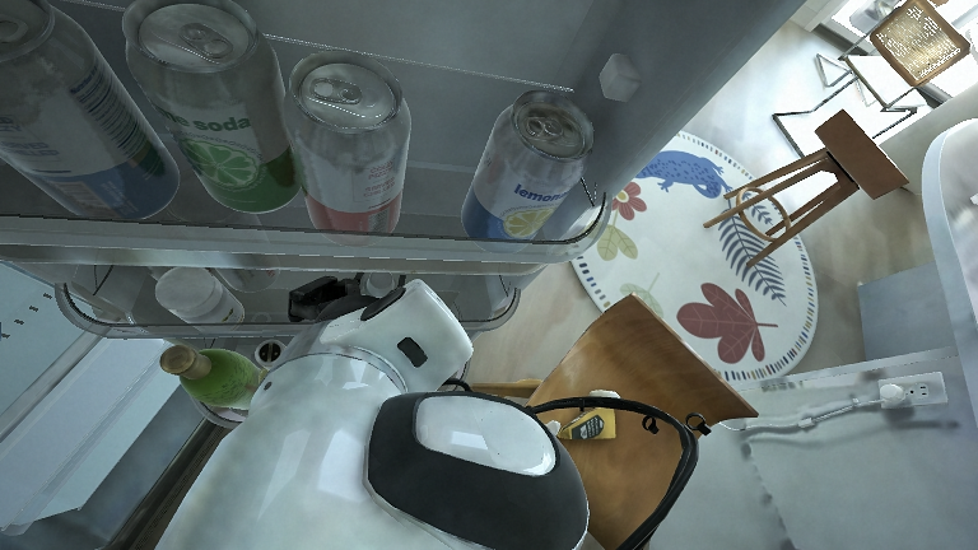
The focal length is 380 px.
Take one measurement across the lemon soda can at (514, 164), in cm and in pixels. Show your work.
True size ≈ 6.3 cm
Edge pixels: (482, 152), (572, 187)
Apparent size = √((572 − 482)² + (187 − 152)²) = 97 px
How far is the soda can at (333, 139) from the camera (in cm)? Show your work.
True size ≈ 6.1 cm
Edge pixels: (287, 137), (408, 143)
Apparent size = √((408 − 287)² + (143 − 137)²) = 121 px
Depth = focal length × true size ÷ apparent size = 380 × 6.1 ÷ 121 = 19.2 cm
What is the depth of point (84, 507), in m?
0.85
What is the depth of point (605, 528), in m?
0.73
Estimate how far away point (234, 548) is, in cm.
11.9
